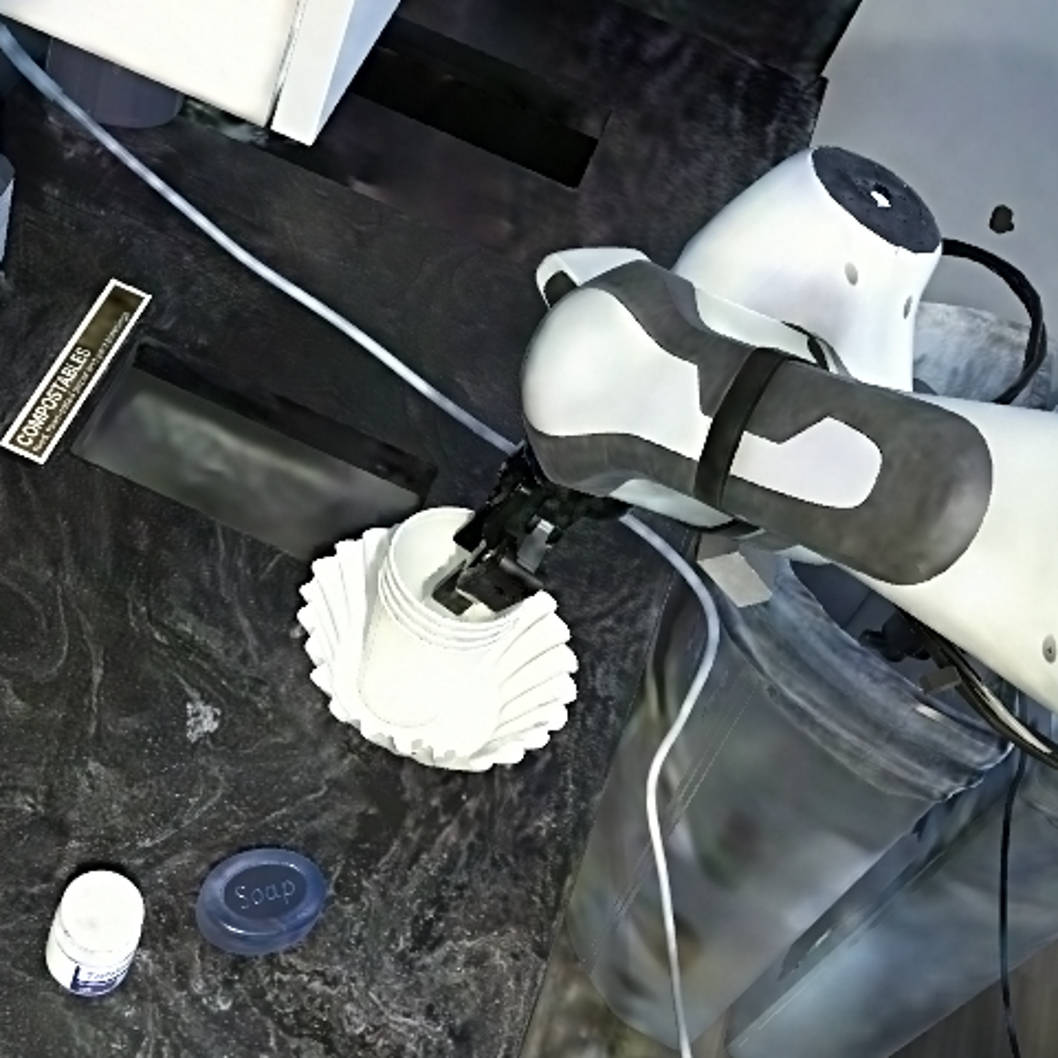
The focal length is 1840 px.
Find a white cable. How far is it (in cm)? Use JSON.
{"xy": [102, 135], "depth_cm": 128.9}
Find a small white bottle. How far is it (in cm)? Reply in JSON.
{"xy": [78, 960], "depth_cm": 98.6}
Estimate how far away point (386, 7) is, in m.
0.826
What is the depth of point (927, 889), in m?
1.627
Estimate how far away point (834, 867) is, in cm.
162.3
